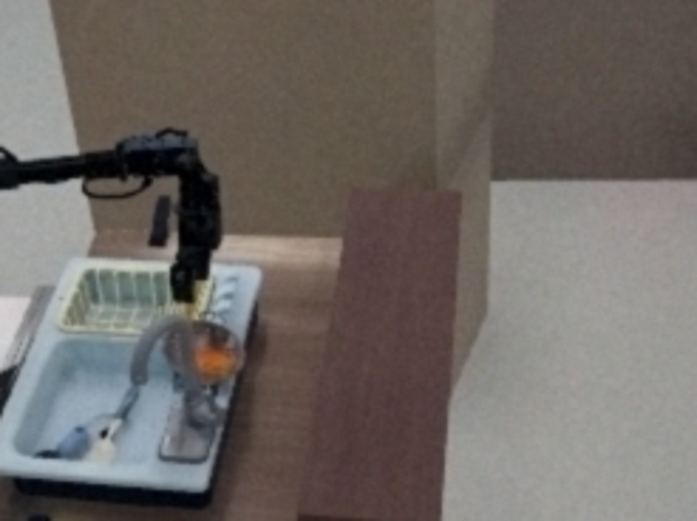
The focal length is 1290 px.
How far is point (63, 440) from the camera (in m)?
1.561
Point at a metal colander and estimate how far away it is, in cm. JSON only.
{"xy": [219, 332], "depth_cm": 158.3}
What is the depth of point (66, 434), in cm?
159.8
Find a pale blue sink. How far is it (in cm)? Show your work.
Pixel: (46, 392)
Endpoints: (28, 352), (237, 405)
Apparent size = sqrt((237 - 28)**2 + (405 - 352)**2) = 216 px
Actual size ~ 27.5 cm
Depth = focal length * actual size / apparent size = 1290 * 27.5 / 216 = 164.2 cm
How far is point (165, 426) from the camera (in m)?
1.507
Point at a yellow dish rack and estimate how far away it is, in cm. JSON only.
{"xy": [191, 312], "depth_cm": 167.2}
